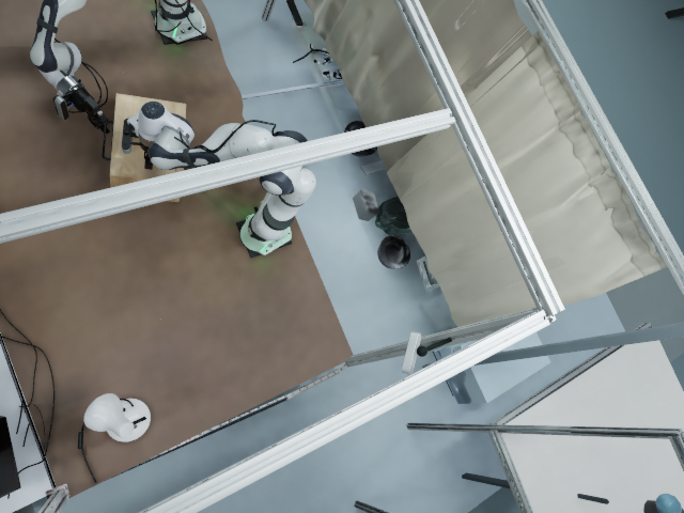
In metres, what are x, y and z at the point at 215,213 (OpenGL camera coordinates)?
(-0.540, 0.184, -2.228)

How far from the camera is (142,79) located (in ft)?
7.444

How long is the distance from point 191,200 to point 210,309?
1.545 ft

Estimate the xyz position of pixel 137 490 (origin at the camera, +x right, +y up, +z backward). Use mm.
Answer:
(-972, -1110, -2483)

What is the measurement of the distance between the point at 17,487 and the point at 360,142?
1.493m

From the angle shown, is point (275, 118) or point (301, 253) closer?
point (301, 253)

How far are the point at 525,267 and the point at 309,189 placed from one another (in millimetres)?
758

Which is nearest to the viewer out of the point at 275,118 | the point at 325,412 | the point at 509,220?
the point at 509,220

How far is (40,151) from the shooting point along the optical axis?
6.679 ft

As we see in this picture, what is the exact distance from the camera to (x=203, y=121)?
232.1 centimetres

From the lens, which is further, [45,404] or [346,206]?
[346,206]

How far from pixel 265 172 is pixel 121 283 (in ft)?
4.061

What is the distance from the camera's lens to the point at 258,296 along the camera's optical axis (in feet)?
7.212

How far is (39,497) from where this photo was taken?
1743mm

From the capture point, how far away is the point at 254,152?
1.575 metres

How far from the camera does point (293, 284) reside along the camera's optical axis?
227.0 centimetres

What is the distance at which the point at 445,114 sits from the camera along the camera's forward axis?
4.013 ft

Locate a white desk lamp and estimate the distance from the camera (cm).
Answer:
(113, 412), 161.2 cm
